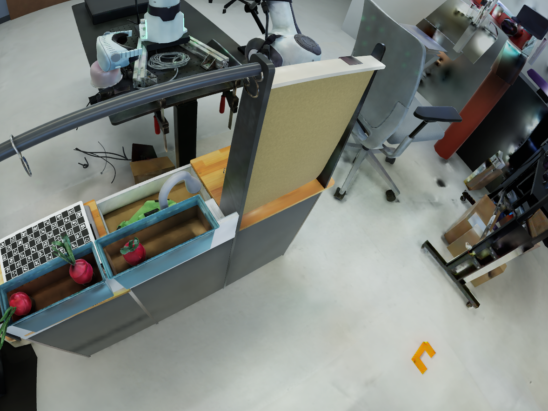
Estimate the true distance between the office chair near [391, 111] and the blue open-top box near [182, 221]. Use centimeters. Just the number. 101.3
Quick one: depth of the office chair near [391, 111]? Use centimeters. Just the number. 121.7
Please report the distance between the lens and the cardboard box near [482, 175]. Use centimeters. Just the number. 193.6
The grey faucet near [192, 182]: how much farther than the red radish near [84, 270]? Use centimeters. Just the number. 16.7
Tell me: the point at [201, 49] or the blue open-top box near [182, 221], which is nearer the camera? blue open-top box near [182, 221]
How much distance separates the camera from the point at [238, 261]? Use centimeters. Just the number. 109.6
